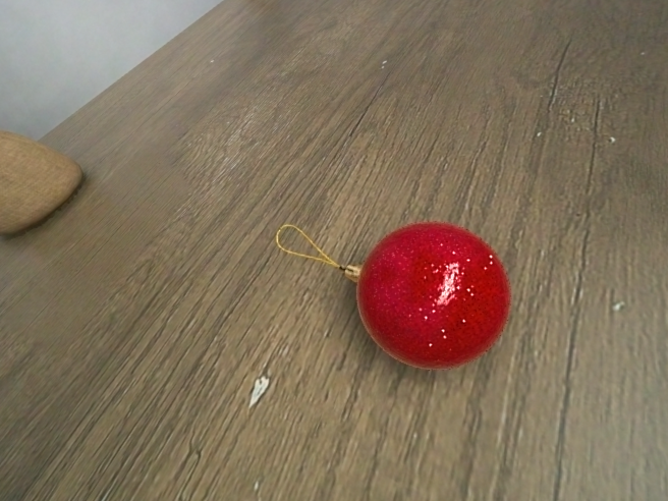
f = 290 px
Of the red ball ornament at pixel column 451, row 275 and the spot at pixel column 398, row 87, the one nearer the lens is the red ball ornament at pixel column 451, row 275.
The estimated distance from the spot at pixel column 75, row 390 to the red ball ornament at pixel column 451, row 275 is 6.6 inches.
The camera is separated from the spot at pixel column 435, row 394 by 3.6 inches.
The estimated depth of the spot at pixel column 496, row 366 from the camera is 3.6 inches.
The camera is separated from the spot at pixel column 660, row 466 by 2.7 inches.
The depth of the spot at pixel column 264, row 352 is 4.6 inches.
